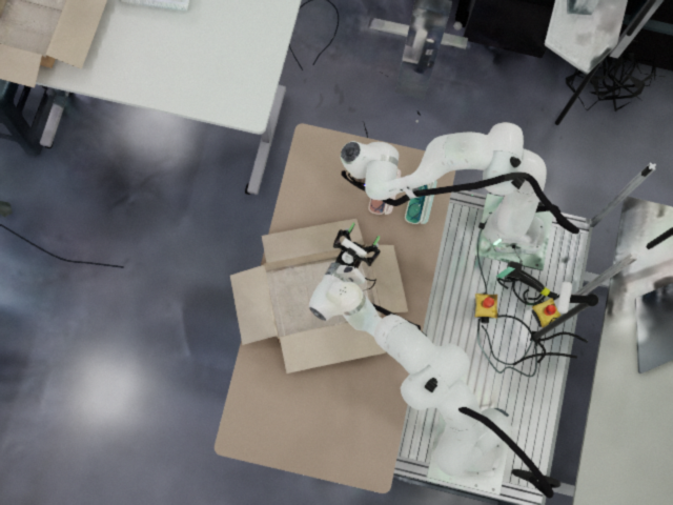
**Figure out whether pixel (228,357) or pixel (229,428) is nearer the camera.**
pixel (229,428)

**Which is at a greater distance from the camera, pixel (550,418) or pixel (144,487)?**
pixel (144,487)

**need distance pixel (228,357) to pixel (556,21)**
1.93m

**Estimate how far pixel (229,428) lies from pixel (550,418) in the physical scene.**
1.12m

